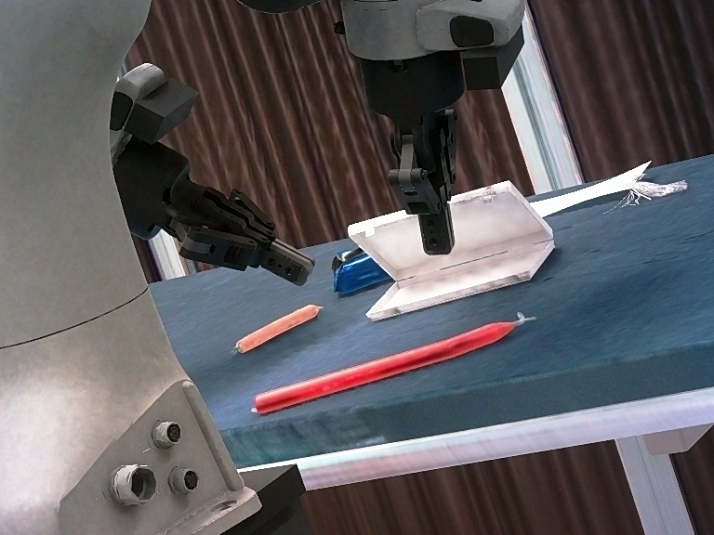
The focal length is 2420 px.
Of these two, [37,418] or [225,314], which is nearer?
[37,418]

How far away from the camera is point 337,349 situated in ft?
6.10

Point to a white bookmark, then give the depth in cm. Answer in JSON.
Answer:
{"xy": [563, 201], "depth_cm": 213.1}

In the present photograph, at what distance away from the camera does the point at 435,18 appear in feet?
5.72

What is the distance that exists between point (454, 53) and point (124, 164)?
0.29m

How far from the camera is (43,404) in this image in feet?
4.63

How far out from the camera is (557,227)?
6.697 feet

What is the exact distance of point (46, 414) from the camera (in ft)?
4.61

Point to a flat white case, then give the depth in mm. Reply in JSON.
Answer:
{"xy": [511, 225], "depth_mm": 1945}

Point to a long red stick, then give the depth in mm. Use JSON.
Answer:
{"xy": [458, 346], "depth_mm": 1698}

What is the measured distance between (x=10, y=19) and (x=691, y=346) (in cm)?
47.6

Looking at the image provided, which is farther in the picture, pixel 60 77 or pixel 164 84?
pixel 164 84

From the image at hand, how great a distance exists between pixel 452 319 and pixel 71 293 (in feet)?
1.57

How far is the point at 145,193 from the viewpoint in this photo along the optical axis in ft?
6.25

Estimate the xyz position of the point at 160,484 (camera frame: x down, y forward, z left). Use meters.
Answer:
(0.127, 1.422, 0.115)

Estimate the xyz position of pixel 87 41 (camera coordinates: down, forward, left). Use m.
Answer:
(-0.128, 1.371, 0.152)

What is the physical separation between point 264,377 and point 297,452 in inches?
6.35

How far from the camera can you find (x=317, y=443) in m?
1.69

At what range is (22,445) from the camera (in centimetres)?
139.9

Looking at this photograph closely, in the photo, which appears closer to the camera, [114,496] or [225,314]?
[114,496]
